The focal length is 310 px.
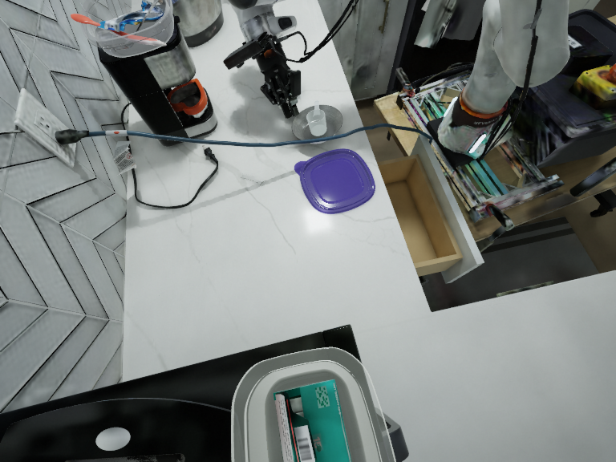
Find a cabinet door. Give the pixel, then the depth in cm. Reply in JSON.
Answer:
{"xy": [376, 20], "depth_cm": 147.8}

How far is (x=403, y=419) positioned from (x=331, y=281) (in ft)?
0.941

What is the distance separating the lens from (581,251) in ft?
5.224

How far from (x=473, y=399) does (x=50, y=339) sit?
720 millimetres

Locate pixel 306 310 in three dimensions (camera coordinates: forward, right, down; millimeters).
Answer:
(645, -3, 166)

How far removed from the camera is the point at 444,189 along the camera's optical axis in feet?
2.590

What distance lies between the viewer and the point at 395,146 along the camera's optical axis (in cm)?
190.6

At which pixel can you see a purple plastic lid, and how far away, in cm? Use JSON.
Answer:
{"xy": [351, 181], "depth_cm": 76.0}

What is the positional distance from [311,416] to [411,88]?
1.075 metres

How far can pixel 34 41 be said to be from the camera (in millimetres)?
563

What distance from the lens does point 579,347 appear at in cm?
59.6

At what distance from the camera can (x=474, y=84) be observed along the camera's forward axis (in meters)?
0.765

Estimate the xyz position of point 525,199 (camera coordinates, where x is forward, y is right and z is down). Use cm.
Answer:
(88.5, 62.8, -9.1)

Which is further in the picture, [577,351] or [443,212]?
[443,212]

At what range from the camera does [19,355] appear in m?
0.411

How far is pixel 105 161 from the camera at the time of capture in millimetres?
711

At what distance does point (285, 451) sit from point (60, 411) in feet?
0.675

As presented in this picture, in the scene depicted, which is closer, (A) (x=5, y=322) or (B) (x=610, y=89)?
(A) (x=5, y=322)

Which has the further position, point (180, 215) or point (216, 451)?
point (180, 215)
